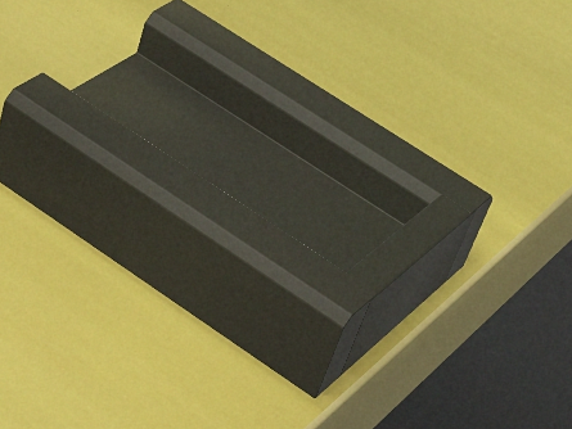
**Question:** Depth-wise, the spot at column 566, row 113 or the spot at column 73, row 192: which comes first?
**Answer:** The spot at column 73, row 192

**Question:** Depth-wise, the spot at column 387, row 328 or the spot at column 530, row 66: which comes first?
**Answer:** The spot at column 387, row 328

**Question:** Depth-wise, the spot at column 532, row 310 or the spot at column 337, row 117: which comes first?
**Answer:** The spot at column 337, row 117

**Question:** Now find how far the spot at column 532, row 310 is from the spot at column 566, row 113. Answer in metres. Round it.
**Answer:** ~0.68 m

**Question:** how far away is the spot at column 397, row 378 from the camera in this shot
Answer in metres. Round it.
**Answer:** ~0.36 m

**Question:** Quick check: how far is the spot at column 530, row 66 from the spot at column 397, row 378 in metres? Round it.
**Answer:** ~0.11 m

